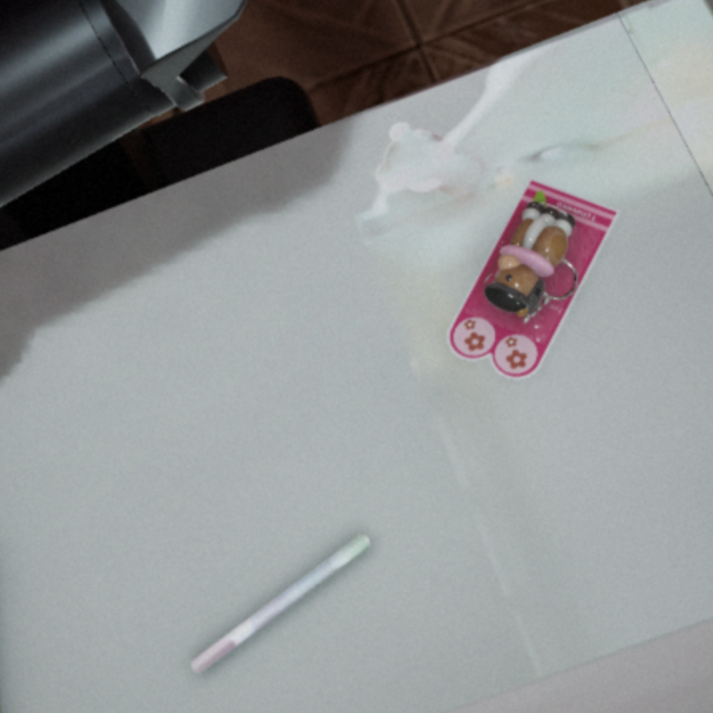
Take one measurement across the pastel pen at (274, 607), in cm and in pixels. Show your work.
Physical size ≈ 12.6 cm
Edges: (192, 669), (367, 538)
Size in the image = √((367 − 192)² + (669 − 538)²) = 219 px
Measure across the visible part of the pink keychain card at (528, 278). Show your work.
Physical size ≈ 6.2 cm
Edges: (487, 257), (574, 301)
Size in the image = √((574 − 487)² + (301 − 257)²) = 97 px
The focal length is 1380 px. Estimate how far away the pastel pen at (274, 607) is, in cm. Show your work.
Depth = focal length × physical size / size in the image = 1380 × 12.6 / 219 = 79.4 cm
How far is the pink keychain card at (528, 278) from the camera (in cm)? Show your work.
Depth = focal length × physical size / size in the image = 1380 × 6.2 / 97 = 88.2 cm
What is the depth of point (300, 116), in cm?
184.0
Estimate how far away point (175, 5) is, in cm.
49.1
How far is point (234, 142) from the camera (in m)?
1.839
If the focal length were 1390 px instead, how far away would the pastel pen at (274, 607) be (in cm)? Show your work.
Depth = focal length × physical size / size in the image = 1390 × 12.6 / 219 = 80.0 cm
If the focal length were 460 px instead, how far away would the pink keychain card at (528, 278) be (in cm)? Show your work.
Depth = focal length × physical size / size in the image = 460 × 6.2 / 97 = 29.4 cm
